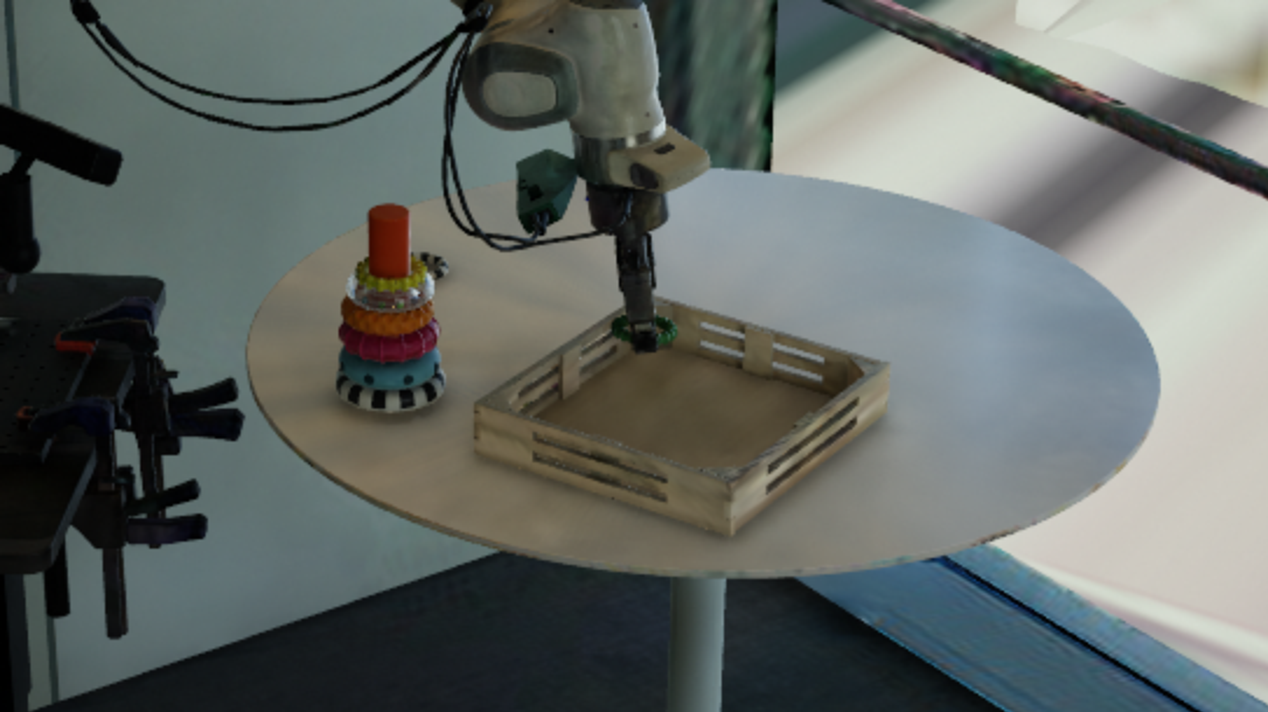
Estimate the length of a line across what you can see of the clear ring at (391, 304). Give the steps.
Actual size ≈ 8.1 cm
Opposite edges: (348, 293), (433, 291)
Size in pixels = √((433 - 348)² + (293 - 291)²) = 85 px
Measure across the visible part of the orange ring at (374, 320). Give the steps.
Actual size ≈ 8.6 cm
Opposite edges: (341, 314), (431, 319)
Size in pixels = √((431 - 341)² + (319 - 314)²) = 90 px
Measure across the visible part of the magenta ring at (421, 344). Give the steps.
Actual size ≈ 9.1 cm
Opposite edges: (341, 342), (436, 340)
Size in pixels = √((436 - 341)² + (342 - 340)²) = 95 px
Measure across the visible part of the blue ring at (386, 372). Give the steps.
Actual size ≈ 9.3 cm
Opposite edges: (340, 367), (438, 367)
Size in pixels = 438 - 340 = 98 px
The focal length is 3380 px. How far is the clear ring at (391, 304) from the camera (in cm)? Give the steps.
Depth = focal length × actual size / size in pixels = 3380 × 8.1 / 85 = 322.1 cm
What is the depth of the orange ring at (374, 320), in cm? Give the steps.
Depth = focal length × actual size / size in pixels = 3380 × 8.6 / 90 = 323.0 cm
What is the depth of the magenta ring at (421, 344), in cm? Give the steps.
Depth = focal length × actual size / size in pixels = 3380 × 9.1 / 95 = 323.8 cm
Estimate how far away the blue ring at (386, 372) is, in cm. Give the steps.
Depth = focal length × actual size / size in pixels = 3380 × 9.3 / 98 = 320.8 cm
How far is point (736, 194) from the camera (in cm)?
375.7
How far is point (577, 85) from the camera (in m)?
3.106
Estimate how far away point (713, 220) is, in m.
3.691
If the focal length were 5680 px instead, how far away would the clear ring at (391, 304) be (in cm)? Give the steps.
Depth = focal length × actual size / size in pixels = 5680 × 8.1 / 85 = 541.3 cm
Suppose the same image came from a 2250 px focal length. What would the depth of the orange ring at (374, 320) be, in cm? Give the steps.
Depth = focal length × actual size / size in pixels = 2250 × 8.6 / 90 = 215.0 cm
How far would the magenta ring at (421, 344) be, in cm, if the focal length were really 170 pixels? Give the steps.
Depth = focal length × actual size / size in pixels = 170 × 9.1 / 95 = 16.3 cm
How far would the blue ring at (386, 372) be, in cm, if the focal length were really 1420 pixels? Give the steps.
Depth = focal length × actual size / size in pixels = 1420 × 9.3 / 98 = 134.8 cm
